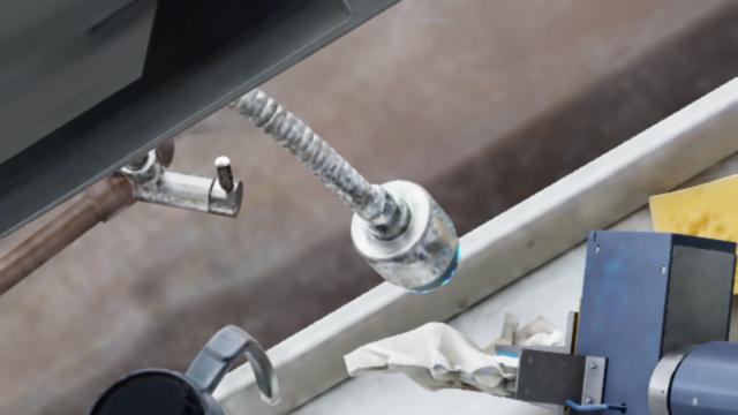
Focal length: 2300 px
Q1. Check whether the distance from the camera to the travel mug at 188,387 is below 2000 millimetres. Yes or no?
A1. Yes

Q2. Tell me the distance between the camera and the flexible metal tap at 422,246. I need it in mm.
A2. 1176 millimetres

Q3. Based on this photo, what's the distance between the spot at 415,231 and the spot at 216,379, in mm?
A3. 157 millimetres

Q4. please estimate depth for the spot at 724,278
I need it in mm.
A4. 1174 millimetres

Q5. From the camera, how far is the spot at 216,379, in mm?
A5. 1257 millimetres

Q6. What distance is there between the flexible metal tap at 422,246 and the travel mug at 188,387, in mm?
A6. 175 millimetres

Q7. Distance from camera to the spot at 642,281: does it exceed 2000 millimetres? Yes or no?
A7. No

Q8. what depth is the spot at 226,360 at
I need it in mm.
A8. 1258 millimetres

